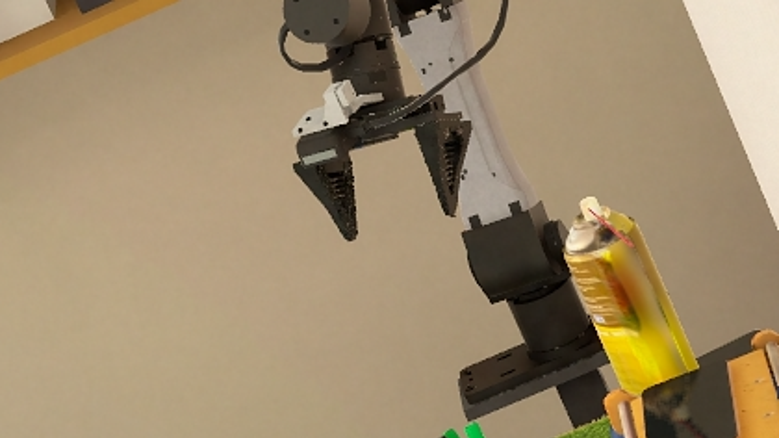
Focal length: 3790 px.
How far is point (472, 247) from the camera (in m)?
3.39
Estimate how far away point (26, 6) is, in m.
4.09
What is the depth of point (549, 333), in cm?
342.7
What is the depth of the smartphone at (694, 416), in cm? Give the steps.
True size ≈ 7.4 cm
Edge pixels: (645, 435), (736, 401)
Apparent size = √((736 - 645)² + (435 - 401)²) = 97 px
Depth = focal length · true size / apparent size = 3790 · 7.4 / 97 = 289.1 cm
